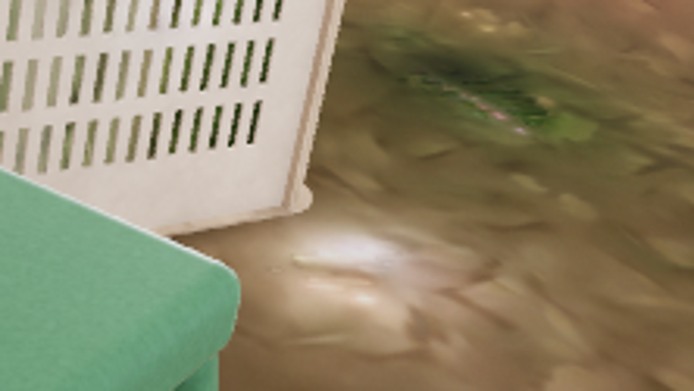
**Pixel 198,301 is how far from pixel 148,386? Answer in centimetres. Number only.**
4.1

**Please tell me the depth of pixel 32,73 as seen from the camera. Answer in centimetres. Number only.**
98.4

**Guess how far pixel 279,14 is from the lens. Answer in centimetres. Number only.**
106.4

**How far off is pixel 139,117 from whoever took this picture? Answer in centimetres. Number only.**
105.4

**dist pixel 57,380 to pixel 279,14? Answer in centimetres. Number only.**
58.2

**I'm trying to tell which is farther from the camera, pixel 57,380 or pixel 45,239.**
pixel 45,239

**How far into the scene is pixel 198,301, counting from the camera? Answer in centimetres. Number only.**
58.1

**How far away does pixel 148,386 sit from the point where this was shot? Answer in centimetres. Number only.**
55.5

